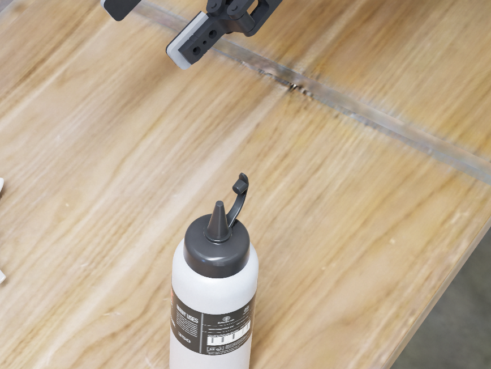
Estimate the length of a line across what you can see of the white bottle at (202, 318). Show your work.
Physical size ≈ 6.1 cm
Edge pixels: (170, 316), (253, 322)
Size in the image = √((253 − 170)² + (322 − 316)²) = 83 px
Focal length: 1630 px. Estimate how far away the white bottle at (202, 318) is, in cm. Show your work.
Depth = focal length × physical size / size in the image = 1630 × 6.1 / 83 = 119.8 cm
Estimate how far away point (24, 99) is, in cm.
141.6
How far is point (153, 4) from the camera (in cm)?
150.0
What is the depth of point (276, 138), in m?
1.404
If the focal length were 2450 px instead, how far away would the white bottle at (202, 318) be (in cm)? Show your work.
Depth = focal length × physical size / size in the image = 2450 × 6.1 / 83 = 180.1 cm
